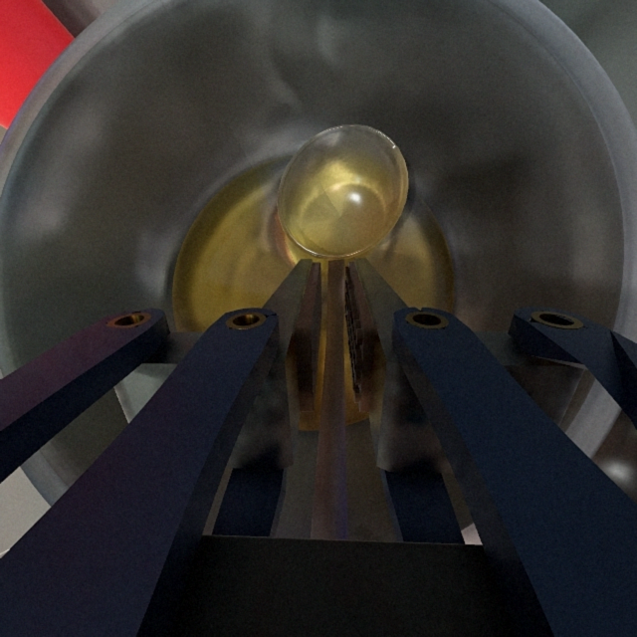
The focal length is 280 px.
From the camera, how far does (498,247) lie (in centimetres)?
10.4

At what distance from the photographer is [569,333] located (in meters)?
0.037

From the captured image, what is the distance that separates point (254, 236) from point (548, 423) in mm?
138

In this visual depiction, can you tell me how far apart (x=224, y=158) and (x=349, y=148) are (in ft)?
0.211

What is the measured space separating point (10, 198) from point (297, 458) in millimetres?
133

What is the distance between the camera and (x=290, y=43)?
10.3 centimetres

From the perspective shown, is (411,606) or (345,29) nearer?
(411,606)

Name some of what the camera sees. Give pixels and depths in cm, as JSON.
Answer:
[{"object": "metal spoon", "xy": [356, 213], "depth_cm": 12.6}]

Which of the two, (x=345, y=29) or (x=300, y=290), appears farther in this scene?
(x=345, y=29)

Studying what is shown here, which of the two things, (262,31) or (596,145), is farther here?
(262,31)

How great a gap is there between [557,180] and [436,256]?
0.052m

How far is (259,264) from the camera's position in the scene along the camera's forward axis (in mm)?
139

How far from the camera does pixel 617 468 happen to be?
1.635 ft

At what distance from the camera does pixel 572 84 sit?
7.0 centimetres

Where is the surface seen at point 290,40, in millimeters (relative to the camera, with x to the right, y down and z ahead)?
(-10, -102, 102)

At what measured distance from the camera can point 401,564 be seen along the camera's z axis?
1.8 centimetres

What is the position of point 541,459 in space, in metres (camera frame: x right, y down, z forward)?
(0.016, 0.010, 0.020)

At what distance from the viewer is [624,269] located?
0.065 meters
